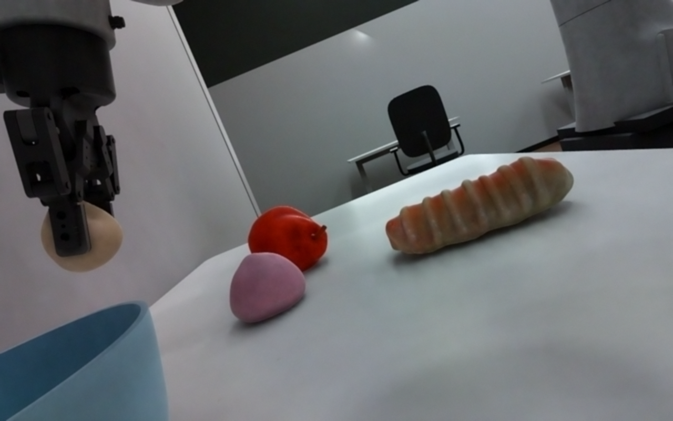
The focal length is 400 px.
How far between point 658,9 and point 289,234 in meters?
0.487

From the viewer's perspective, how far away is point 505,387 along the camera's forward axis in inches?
5.86

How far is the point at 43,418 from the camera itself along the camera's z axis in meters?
0.094

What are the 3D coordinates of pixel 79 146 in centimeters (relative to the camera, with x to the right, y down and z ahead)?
(-19.6, -4.9, 30.8)

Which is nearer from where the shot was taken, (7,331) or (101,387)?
(101,387)

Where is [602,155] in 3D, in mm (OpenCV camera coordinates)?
(273, -56, 414)

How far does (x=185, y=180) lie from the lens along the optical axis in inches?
36.85

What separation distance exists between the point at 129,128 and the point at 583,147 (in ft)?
2.484

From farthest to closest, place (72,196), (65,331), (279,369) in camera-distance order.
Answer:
1. (72,196)
2. (279,369)
3. (65,331)

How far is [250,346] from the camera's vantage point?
0.289 meters

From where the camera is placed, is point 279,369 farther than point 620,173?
No

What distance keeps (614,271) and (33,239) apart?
20.31 inches

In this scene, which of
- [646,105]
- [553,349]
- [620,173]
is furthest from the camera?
[646,105]

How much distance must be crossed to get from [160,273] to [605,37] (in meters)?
0.704

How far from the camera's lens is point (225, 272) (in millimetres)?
626

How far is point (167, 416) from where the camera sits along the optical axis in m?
0.147

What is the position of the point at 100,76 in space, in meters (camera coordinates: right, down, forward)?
(-0.186, -0.106, 0.319)

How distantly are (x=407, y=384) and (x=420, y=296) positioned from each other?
88 millimetres

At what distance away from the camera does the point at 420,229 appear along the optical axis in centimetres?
32.0

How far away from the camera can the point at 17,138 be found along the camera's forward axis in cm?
26.6

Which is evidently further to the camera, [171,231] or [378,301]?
[171,231]

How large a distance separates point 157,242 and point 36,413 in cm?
64.5

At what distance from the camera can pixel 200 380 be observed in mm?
264
